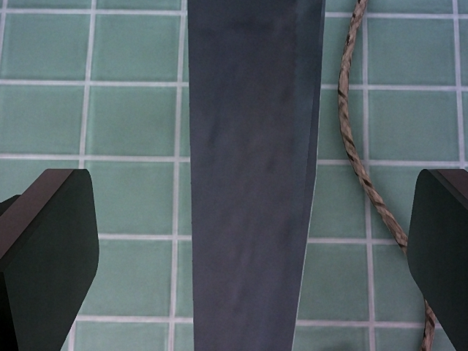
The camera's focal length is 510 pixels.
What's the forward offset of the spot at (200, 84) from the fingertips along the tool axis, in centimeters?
2.5 cm
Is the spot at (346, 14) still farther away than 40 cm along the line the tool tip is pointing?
nope
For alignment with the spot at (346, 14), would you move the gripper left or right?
right
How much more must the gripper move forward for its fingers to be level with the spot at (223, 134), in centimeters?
1.8 cm
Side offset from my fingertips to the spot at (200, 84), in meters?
0.011 m to the left
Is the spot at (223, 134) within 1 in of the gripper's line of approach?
yep
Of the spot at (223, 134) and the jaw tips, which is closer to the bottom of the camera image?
the jaw tips
